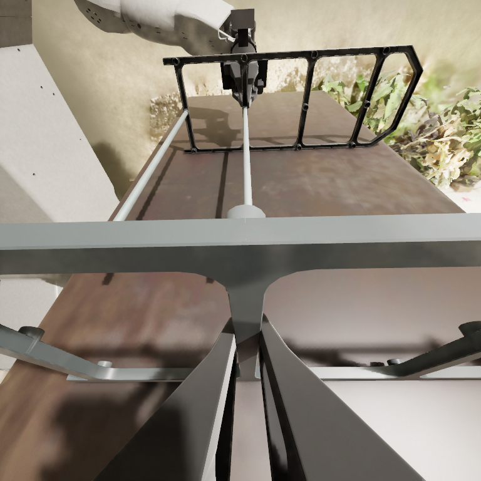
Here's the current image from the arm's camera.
Question: What is the lateral distance, with direction, from the gripper tips to the pale grey rod at (x=133, y=199), in cm?
Answer: 12.1 cm to the left.

Question: How far is the pale grey rod at (x=133, y=199) in front of your fingers, counting only the direction they point, in cm?
Answer: 13.7 cm.

